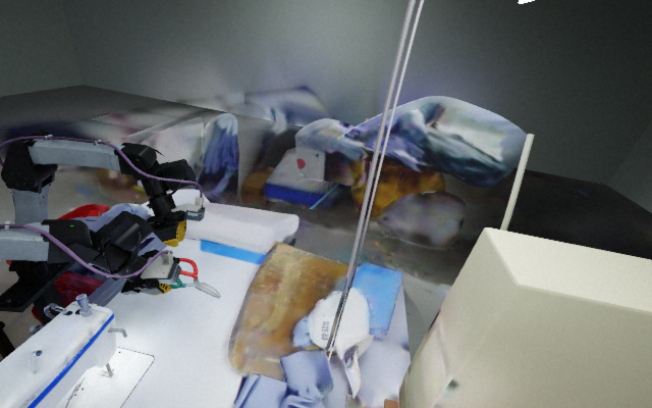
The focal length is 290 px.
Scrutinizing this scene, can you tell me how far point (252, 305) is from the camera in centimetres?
90.2

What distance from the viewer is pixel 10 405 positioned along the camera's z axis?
1.436 ft

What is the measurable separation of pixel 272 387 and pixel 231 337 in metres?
0.177

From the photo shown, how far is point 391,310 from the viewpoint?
36.61 inches

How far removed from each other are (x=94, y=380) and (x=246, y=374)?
0.339m

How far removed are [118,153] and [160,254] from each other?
0.275 meters

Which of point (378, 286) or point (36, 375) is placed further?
point (378, 286)

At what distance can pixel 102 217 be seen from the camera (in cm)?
130.7

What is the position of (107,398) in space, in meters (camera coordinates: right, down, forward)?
(-0.484, 0.430, 0.649)

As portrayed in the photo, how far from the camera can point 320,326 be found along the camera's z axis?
86.1 cm

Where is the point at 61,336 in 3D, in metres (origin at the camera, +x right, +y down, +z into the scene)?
(-0.483, 0.241, 0.535)

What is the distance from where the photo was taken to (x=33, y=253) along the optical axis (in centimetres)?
52.7

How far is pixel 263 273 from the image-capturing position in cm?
102.0

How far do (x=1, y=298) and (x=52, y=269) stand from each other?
0.412 ft

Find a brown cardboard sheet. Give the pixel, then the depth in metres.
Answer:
[275,282], 0.994 metres

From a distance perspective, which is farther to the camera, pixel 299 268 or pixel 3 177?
pixel 299 268

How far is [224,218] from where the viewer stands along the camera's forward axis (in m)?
1.343

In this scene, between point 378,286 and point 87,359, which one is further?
point 378,286
